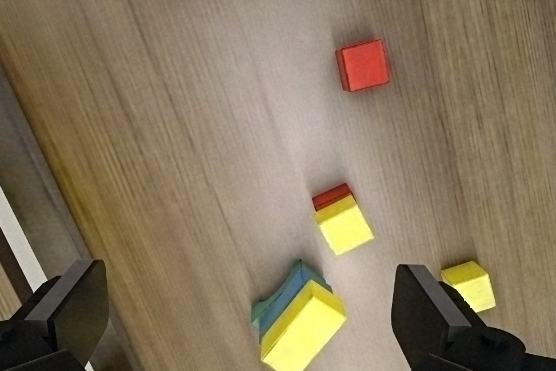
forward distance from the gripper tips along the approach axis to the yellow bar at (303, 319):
15.5 cm
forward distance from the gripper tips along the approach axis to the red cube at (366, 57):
21.7 cm
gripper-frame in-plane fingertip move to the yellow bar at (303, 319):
right by 3.2 cm and down by 10.3 cm
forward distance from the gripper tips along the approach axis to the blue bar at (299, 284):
18.9 cm
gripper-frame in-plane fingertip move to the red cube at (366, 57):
right by 7.6 cm and up by 6.4 cm
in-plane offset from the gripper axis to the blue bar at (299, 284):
right by 3.2 cm and down by 9.4 cm
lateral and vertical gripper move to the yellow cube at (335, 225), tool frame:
right by 5.6 cm and down by 4.7 cm
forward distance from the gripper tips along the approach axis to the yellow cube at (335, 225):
18.6 cm
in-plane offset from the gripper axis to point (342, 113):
right by 6.7 cm and up by 2.3 cm
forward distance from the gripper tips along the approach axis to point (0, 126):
25.1 cm
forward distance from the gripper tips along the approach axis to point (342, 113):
24.6 cm
